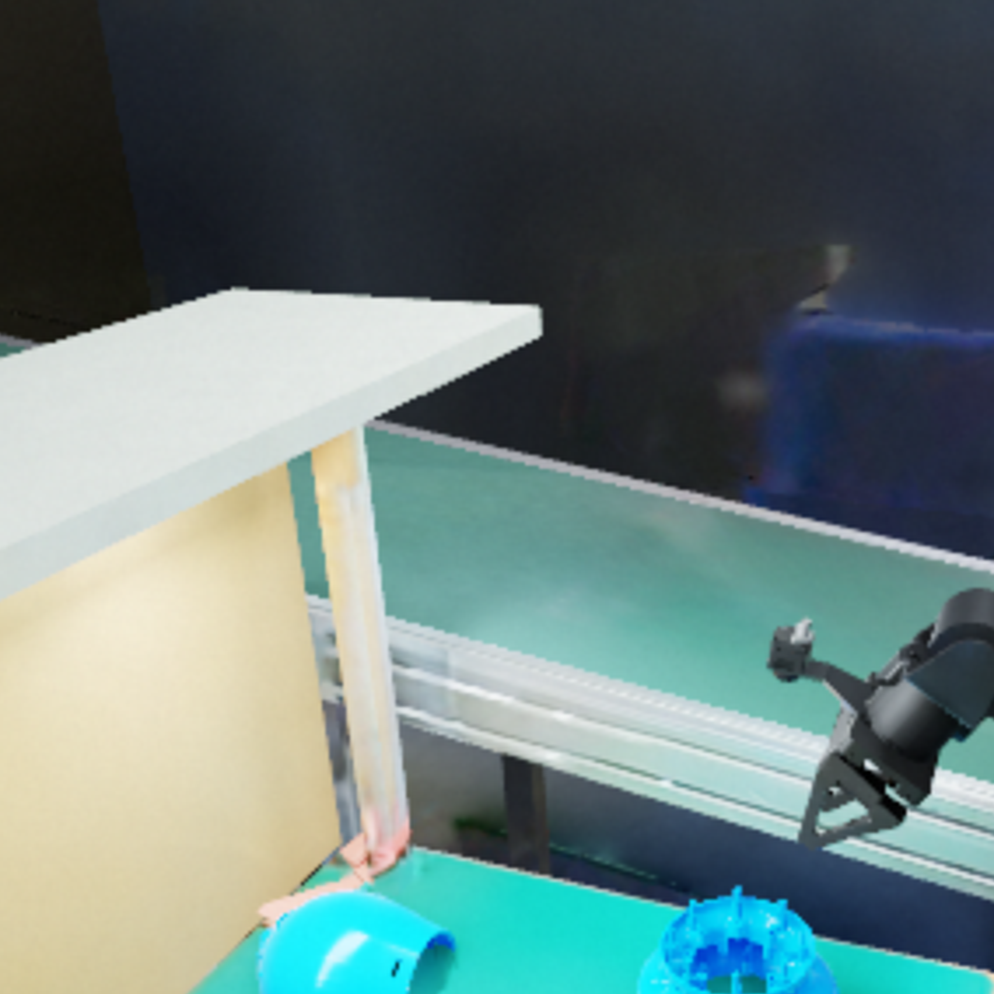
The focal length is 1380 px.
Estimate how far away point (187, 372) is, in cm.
81.2
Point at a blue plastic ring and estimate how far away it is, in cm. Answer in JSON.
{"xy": [796, 943], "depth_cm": 101.3}
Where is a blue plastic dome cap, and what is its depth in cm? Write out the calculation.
Position in the image: (327, 985)
Edge pixels: (259, 957), (420, 957)
Size in pixels = 420 - 259 = 161 px
Physical size ≈ 12.6 cm
Depth = focal length · physical size / size in pixels = 1380 · 12.6 / 161 = 108.0 cm
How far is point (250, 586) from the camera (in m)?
1.070
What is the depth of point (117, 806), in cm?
96.2
